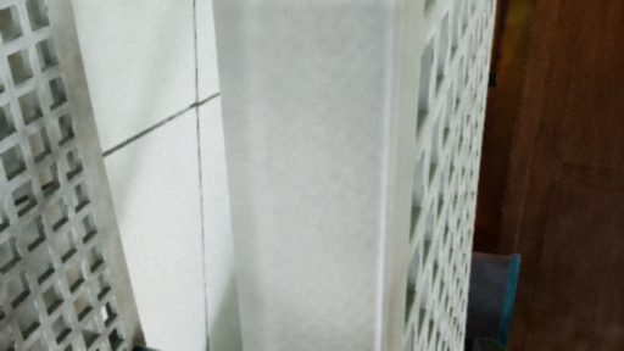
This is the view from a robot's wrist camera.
Q: Estimate the distance from the camera to the surface at (340, 17). In millimetres, please.
A: 80 mm.
Q: In terms of distance to the camera, which is greater: the surface at (334, 101) or the grey grid shelf at (100, 243)?
A: The grey grid shelf at (100, 243).
Q: Give me the depth of the surface at (233, 299). In millimetres, please.
A: 710 mm.
Q: Which is at a greater distance from the camera, the surface at (127, 133) or the surface at (68, 32)?
A: The surface at (127, 133).
Q: I'm wondering how far the grey grid shelf at (100, 243) is from the surface at (340, 17). In millimetres, please.
A: 331 mm.
Q: Does the surface at (24, 336) lie beyond 600 mm of the camera?
A: No.
Q: Say the depth of the surface at (124, 209). In millimetres, please.
A: 481 mm.
Q: How far apart are the surface at (24, 336) and the surface at (127, 133) in real space, point to point, in millimetres?
A: 180 mm.
